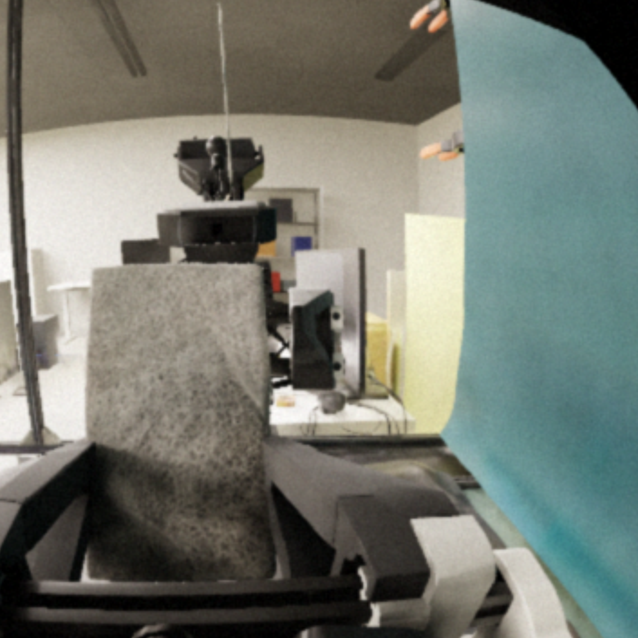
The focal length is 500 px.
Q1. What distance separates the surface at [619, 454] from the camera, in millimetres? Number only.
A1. 455

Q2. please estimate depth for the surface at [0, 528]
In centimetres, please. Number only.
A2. 6.8

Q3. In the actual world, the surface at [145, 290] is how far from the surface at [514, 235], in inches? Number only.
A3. 24.8

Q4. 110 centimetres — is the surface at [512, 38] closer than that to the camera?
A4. Yes.

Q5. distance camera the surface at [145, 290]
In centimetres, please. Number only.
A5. 15.7

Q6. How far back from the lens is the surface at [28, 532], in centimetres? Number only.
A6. 7.7

